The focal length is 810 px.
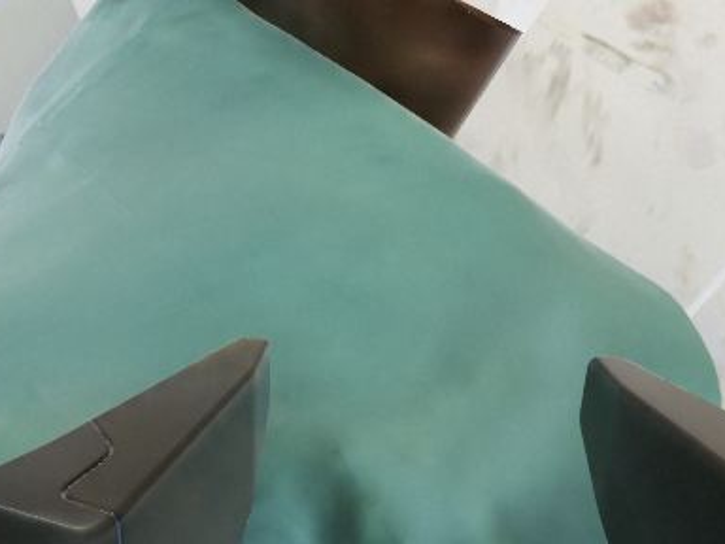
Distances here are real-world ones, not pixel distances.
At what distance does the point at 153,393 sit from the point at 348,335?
0.230ft

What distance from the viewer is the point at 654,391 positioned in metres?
0.093

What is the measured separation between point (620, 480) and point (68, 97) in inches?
8.29

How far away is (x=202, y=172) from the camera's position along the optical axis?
0.200 m

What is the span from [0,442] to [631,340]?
0.423 ft

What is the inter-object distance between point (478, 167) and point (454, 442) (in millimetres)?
87

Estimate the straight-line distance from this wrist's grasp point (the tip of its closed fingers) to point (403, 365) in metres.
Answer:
0.037

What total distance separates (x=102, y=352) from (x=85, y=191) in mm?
65

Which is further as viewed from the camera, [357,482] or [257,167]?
[257,167]

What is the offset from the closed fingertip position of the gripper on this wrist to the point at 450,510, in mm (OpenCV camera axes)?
(6, 25, 28)

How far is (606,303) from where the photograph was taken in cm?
18.5

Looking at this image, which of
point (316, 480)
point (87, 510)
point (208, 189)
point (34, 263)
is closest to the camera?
point (87, 510)

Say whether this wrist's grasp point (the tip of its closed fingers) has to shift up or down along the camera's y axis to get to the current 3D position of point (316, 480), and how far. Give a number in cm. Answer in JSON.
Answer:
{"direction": "down", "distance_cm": 2.0}

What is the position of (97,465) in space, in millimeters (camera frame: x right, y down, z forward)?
(-22, 16, 67)

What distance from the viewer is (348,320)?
0.154 meters

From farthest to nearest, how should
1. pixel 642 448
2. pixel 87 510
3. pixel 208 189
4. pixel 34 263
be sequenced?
pixel 208 189 > pixel 34 263 > pixel 642 448 > pixel 87 510

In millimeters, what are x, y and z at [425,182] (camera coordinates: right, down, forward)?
(15, -22, 197)

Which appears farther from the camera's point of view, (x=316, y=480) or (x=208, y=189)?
(x=208, y=189)

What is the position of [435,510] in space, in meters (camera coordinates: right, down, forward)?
(0.012, 0.041, 0.138)

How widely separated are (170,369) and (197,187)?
0.063m

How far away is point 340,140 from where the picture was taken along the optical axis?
0.212 metres

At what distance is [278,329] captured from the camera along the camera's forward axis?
0.150m

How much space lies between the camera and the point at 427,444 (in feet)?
0.462

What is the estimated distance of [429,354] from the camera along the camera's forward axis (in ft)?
0.495

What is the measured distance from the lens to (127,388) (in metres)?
0.140

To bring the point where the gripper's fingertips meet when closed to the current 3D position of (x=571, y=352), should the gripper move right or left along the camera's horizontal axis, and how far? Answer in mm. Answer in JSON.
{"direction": "right", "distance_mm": 35}

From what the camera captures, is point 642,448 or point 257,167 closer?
point 642,448
